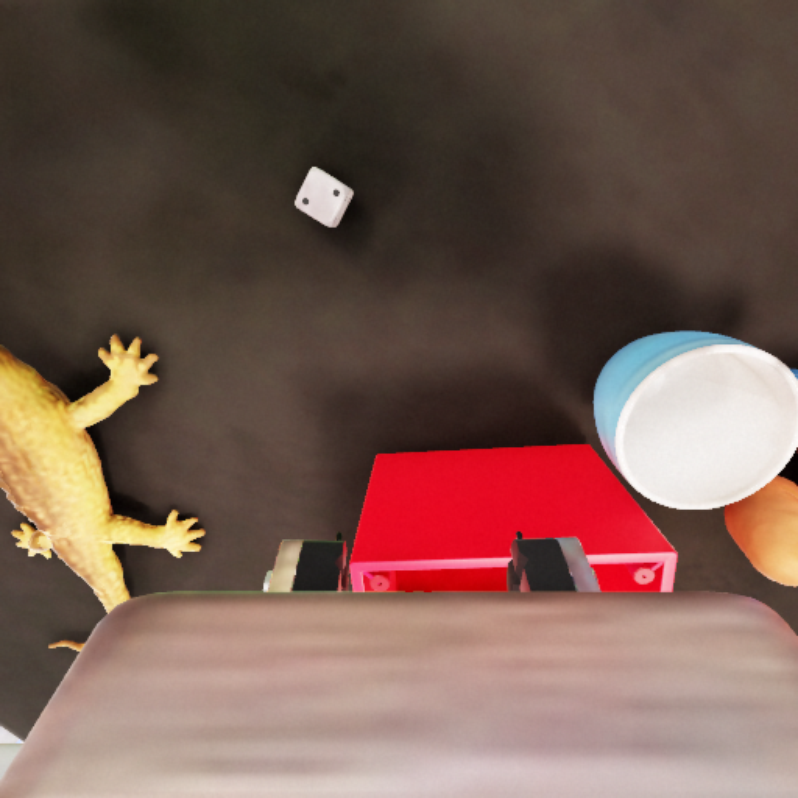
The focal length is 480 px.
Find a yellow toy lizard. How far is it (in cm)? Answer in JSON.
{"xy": [53, 438], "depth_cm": 20.0}
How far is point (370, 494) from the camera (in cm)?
19.1
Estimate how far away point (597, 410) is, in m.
0.176
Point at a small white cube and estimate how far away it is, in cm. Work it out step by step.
Position in the image: (310, 198)
Edge pixels: (302, 187), (345, 208)
Size in the image = √((345 - 302)² + (208 - 187)²) = 48 px
Real size ≈ 1.8 cm
Distance from the camera = focal length · real size / size in the image = 480 · 1.8 / 48 = 18.0 cm
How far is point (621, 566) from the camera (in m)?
0.181
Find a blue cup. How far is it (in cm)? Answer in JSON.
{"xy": [728, 410], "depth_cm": 18.4}
